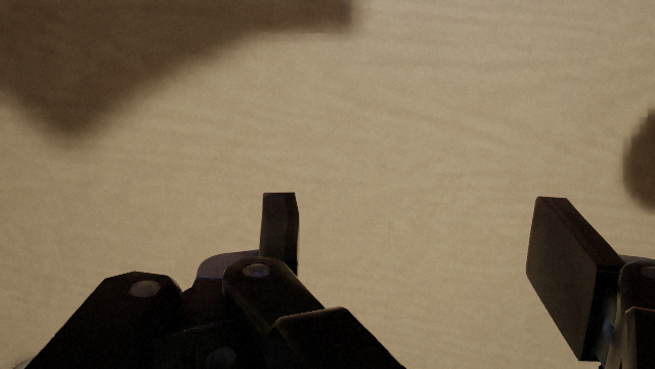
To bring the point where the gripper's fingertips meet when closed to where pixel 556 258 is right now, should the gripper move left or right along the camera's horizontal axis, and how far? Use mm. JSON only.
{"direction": "right", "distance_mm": 30}

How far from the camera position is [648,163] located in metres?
0.457

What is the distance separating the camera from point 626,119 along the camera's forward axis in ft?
1.441

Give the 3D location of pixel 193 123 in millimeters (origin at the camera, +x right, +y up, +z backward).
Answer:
(-82, 37, -431)

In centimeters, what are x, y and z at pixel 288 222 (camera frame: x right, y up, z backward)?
(-0.8, -0.8, -14.7)

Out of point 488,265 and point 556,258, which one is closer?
point 556,258

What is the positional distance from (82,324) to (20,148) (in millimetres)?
369

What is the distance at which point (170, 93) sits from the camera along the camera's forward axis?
0.421 metres

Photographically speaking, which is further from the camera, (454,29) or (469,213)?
(469,213)

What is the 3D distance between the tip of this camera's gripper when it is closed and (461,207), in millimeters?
304

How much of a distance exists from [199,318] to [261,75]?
31.2 centimetres

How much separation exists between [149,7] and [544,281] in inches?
11.85

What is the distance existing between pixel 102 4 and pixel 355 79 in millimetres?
149

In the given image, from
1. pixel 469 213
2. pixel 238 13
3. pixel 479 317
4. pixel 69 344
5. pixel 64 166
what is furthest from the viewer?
pixel 479 317

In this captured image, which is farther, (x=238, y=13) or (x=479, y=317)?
(x=479, y=317)

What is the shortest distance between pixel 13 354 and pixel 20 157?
17.4cm

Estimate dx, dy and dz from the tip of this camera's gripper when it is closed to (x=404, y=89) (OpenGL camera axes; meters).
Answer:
(0.026, 0.067, -0.250)

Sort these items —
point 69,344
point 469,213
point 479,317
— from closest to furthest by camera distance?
point 69,344, point 469,213, point 479,317

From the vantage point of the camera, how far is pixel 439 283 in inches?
19.86

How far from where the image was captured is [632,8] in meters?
0.402

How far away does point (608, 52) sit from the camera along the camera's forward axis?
41.6 centimetres

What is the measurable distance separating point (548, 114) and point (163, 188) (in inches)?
9.74

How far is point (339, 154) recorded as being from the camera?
0.446m

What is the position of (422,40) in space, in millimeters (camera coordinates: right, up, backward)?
(55, 83, -408)

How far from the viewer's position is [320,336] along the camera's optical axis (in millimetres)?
96

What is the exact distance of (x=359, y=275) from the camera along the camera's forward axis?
498mm

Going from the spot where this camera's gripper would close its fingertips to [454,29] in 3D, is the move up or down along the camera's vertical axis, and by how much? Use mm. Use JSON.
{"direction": "up", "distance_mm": 99}
